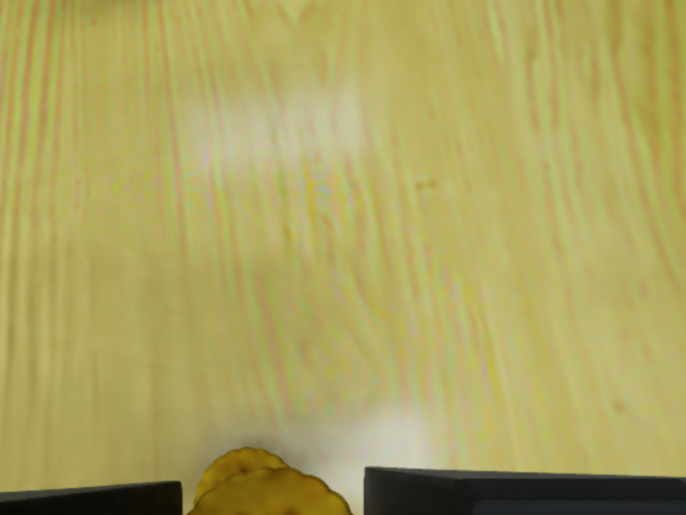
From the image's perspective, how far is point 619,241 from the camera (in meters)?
0.255

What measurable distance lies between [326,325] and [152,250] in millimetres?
72

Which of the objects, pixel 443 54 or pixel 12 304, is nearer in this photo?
pixel 12 304

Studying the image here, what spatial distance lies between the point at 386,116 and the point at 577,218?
88 millimetres

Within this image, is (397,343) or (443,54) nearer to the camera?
(397,343)

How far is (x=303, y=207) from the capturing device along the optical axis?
255 millimetres

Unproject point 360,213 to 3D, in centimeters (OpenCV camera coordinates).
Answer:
(0.7, -1.7, 25.5)

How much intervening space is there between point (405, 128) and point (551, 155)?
6.1cm

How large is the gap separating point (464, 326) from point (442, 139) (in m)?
0.081

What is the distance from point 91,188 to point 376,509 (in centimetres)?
20.5

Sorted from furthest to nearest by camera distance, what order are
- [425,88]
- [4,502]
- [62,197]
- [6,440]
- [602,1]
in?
[602,1] → [425,88] → [62,197] → [6,440] → [4,502]

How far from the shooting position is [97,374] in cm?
22.7

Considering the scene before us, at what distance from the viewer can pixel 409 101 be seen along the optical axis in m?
0.277

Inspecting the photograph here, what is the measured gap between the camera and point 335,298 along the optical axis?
24.1 cm

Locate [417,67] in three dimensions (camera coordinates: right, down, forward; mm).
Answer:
(33, -83, 284)

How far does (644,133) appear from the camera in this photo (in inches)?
10.82

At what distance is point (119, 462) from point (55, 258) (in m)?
0.080

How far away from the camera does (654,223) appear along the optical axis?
0.848 ft

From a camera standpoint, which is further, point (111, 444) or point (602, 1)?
point (602, 1)

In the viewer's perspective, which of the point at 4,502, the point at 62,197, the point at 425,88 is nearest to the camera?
the point at 4,502

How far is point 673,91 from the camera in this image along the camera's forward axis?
0.284m

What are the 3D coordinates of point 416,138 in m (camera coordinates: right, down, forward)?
(0.031, -0.049, 0.270)

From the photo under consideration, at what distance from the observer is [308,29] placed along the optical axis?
28.9 cm
